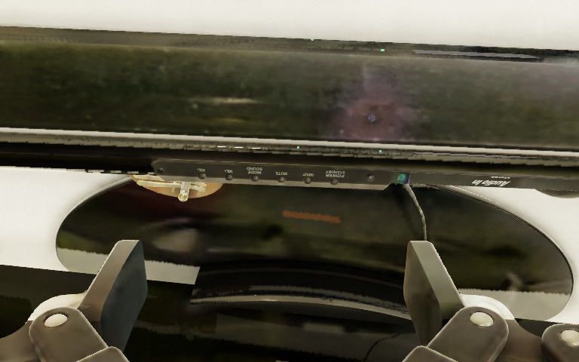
I'm wondering how far point (x=1, y=262) is from the black soundbar near (x=457, y=109). I need it in centimetres. Just the number.
36.9

Which of the two, point (x=100, y=3) or the black soundbar near (x=457, y=109), is further from the camera?
point (x=100, y=3)

In terms of distance to the camera, which is greater: point (x=385, y=320) or point (x=124, y=300)?
point (x=385, y=320)

